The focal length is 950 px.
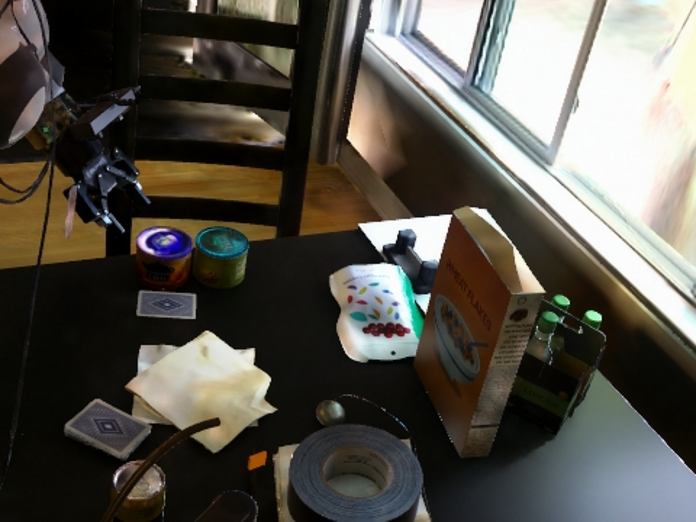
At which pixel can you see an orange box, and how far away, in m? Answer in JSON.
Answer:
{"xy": [467, 329], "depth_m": 1.271}

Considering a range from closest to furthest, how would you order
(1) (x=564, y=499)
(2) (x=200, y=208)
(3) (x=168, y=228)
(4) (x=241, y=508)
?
(4) (x=241, y=508) < (1) (x=564, y=499) < (3) (x=168, y=228) < (2) (x=200, y=208)

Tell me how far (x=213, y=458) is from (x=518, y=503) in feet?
1.335

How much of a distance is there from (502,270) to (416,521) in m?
0.323

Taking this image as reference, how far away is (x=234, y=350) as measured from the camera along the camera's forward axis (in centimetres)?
140.3

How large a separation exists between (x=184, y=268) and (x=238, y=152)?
1.756 ft

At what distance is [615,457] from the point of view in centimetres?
136.4

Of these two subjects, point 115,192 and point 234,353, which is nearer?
point 234,353

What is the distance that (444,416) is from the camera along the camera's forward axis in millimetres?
1356

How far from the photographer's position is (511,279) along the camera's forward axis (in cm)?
117.3

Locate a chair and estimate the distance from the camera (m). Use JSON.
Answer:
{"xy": [231, 210], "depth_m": 2.045}

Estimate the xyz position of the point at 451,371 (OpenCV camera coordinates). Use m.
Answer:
(0.145, 0.155, 1.326)

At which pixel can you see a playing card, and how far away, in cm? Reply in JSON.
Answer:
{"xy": [183, 305], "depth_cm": 148.6}

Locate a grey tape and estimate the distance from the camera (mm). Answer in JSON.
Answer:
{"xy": [305, 500], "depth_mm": 1056}

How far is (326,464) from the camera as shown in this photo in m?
1.117

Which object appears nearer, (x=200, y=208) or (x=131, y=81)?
(x=131, y=81)

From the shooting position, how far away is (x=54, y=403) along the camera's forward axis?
1.274 meters

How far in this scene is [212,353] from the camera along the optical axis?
138.2cm

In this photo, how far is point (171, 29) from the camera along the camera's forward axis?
1870 millimetres

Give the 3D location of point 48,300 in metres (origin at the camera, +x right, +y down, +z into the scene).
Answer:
(-0.449, 0.060, 1.444)

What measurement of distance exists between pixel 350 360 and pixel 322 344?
52 millimetres

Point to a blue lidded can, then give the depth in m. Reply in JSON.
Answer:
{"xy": [179, 270], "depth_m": 1.503}

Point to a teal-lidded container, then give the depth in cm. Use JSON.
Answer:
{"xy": [212, 247], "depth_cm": 151.8}
